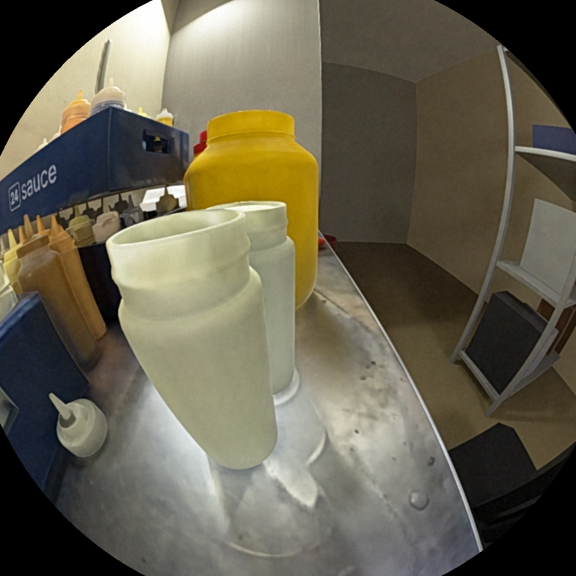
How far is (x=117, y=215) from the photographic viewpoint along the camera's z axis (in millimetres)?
247

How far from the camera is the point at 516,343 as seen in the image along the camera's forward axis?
0.599 metres

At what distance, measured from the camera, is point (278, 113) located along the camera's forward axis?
6.63 inches

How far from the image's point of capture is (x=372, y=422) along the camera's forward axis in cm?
14.4

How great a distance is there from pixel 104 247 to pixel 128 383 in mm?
176

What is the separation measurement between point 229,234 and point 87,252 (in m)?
0.314

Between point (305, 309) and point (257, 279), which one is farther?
point (305, 309)

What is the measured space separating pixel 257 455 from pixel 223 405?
0.221 ft

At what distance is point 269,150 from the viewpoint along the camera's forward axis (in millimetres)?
167

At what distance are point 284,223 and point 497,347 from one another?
1234 mm

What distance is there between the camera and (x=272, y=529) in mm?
76

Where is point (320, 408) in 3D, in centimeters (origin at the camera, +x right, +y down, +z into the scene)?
(2.6, 9.8, 16.1)

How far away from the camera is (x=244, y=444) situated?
9.3 cm

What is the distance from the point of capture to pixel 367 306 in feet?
0.963

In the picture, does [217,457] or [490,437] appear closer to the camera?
[217,457]

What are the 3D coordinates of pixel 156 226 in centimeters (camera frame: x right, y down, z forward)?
(-5.6, -2.6, 8.1)

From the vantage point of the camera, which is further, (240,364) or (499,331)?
(499,331)
